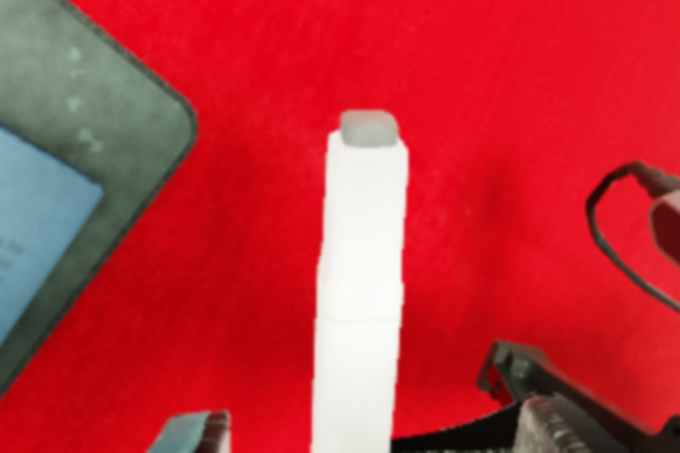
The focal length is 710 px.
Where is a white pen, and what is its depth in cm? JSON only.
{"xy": [360, 398], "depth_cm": 14.4}
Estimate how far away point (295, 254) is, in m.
0.322
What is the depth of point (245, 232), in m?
0.306
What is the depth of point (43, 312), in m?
0.264
